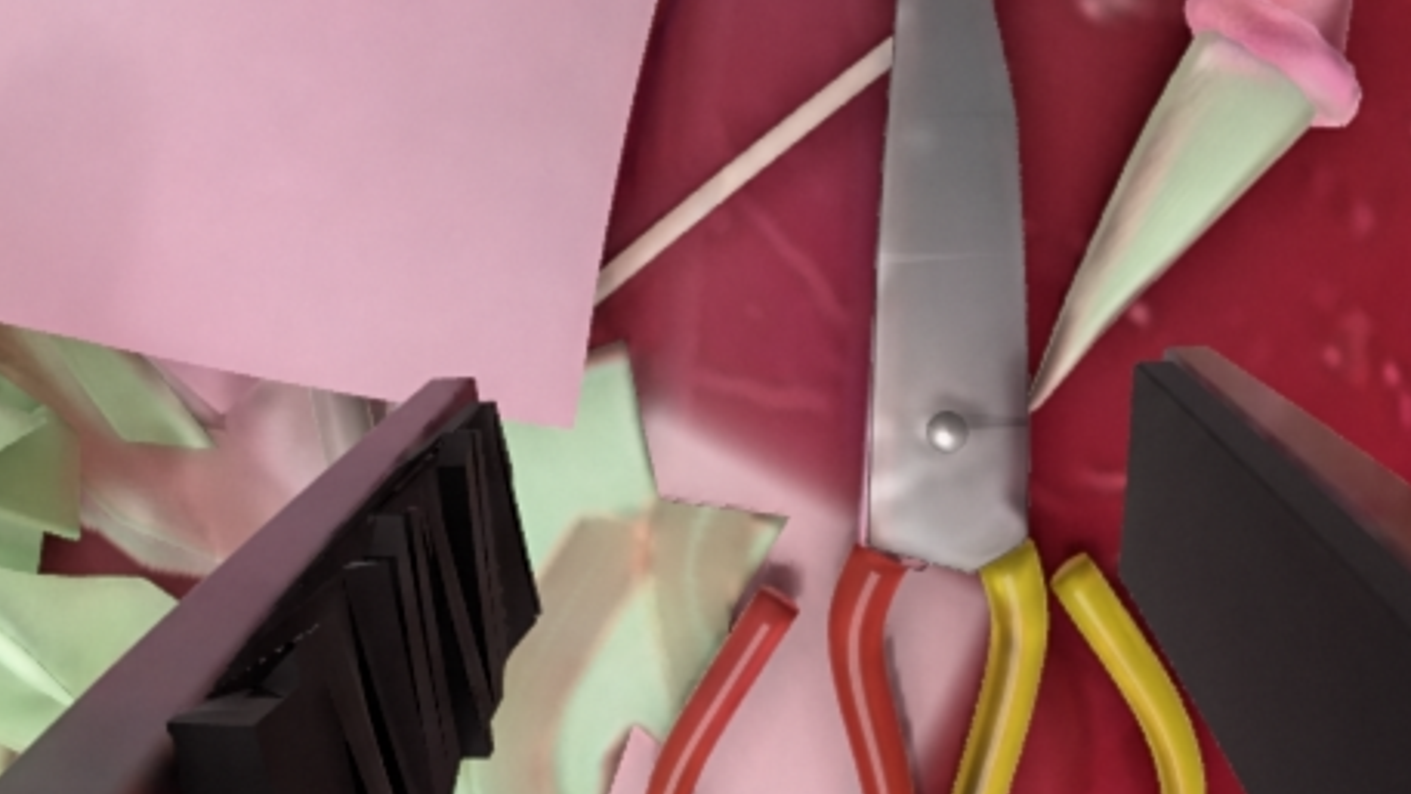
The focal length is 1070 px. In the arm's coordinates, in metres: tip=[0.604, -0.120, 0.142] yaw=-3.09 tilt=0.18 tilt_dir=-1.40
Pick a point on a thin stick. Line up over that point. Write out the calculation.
Thin stick: pixel (625, 261)
Going straight down, the gripper lands at: (819, 351)
Offset right in the image ≈ -0.034 m
Offset up in the image ≈ 0.018 m
Image right, in the arm's axes = (cos(yaw), sin(yaw)) = (cos(-3.09), sin(-3.09)) = (-0.999, -0.052)
Image up, in the arm's axes = (-sin(yaw), cos(yaw)) = (0.052, -0.999)
Move = offset right × image right + offset up × image up = -0.034 × (-0.999, -0.052) + 0.018 × (0.052, -0.999) = (0.035, -0.016) m
Target = tip + move = (0.604, -0.120) + (0.035, -0.016) = (0.639, -0.136) m
Distance to move = √(0.035² + (-0.016)²) = 0.038 m
Lined up to begin with (within 0.02 m)? 0.038 ≥ 0.02, so no
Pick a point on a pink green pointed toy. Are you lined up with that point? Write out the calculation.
Pink green pointed toy: pixel (1285, 1)
Going straight down, the gripper lands at: (819, 351)
Offset right in the image ≈ 0.081 m
Offset up in the image ≈ 0.059 m
Image right, in the arm's axes = (cos(yaw), sin(yaw)) = (cos(-3.09), sin(-3.09)) = (-0.999, -0.052)
Image up, in the arm's axes = (-sin(yaw), cos(yaw)) = (0.052, -0.999)
Move = offset right × image right + offset up × image up = 0.081 × (-0.999, -0.052) + 0.059 × (0.052, -0.999) = (-0.078, -0.063) m
Target = tip + move = (0.604, -0.120) + (-0.078, -0.063) = (0.526, -0.183) m
Distance to move = √((-0.078)² + (-0.063)²) = 0.100 m
Lined up (within 0.02 m)? 0.100 ≥ 0.02, so no
